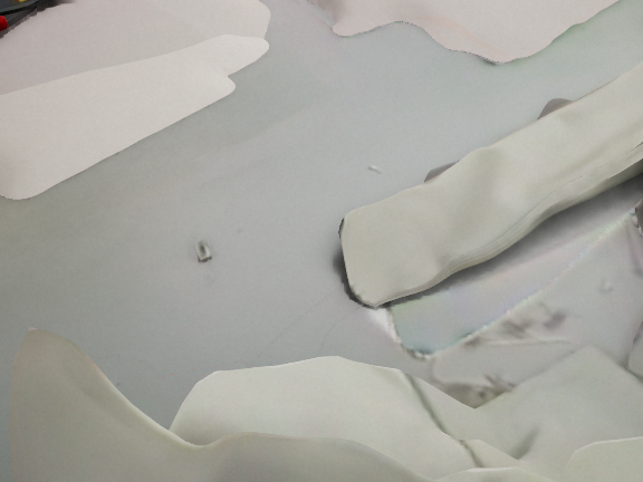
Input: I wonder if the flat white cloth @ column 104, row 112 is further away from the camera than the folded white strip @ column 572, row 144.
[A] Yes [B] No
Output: [A]
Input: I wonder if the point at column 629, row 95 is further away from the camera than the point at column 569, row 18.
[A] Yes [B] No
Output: [B]
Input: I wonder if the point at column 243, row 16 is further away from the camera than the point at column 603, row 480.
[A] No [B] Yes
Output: [B]
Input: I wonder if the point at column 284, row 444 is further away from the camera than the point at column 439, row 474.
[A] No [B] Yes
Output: [A]
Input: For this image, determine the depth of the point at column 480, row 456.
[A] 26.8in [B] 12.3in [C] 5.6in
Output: [B]
